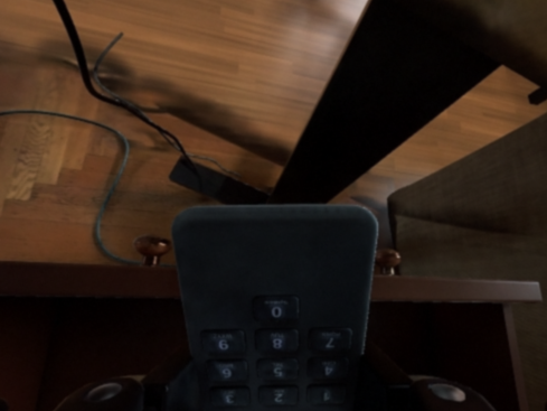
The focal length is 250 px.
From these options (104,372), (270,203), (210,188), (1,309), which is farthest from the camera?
(210,188)

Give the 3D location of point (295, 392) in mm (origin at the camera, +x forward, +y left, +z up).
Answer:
(62, -7, -51)

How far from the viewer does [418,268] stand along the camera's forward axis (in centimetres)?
69.2

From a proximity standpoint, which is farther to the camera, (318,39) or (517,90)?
(517,90)

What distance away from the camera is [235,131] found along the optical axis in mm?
887

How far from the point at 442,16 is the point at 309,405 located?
214mm

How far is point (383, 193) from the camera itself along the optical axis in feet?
3.02

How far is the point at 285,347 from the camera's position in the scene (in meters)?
0.06

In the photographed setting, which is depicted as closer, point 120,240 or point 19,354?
point 19,354

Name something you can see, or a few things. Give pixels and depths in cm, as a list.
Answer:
- dark gray remote [254,344]: 5.9 cm

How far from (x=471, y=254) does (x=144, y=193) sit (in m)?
0.87

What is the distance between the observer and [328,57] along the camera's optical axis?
1.07 metres

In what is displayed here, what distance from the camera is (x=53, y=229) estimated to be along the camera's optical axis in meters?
0.69

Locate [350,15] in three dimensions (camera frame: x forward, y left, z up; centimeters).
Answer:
(117.0, -34.7, 80.4)

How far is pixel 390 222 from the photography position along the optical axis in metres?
0.82

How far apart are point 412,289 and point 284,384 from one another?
0.12 m

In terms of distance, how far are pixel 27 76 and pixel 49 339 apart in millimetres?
956

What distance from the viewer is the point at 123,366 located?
18.6cm
